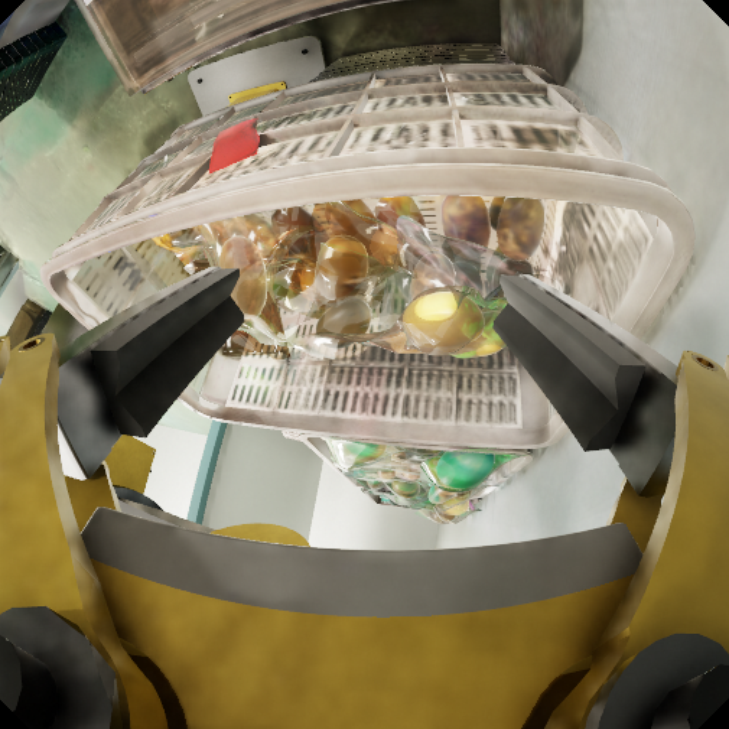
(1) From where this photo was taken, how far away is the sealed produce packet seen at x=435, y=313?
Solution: 13.6 in
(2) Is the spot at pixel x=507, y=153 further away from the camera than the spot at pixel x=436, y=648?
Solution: yes
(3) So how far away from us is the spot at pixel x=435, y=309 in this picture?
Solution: 13.6 in
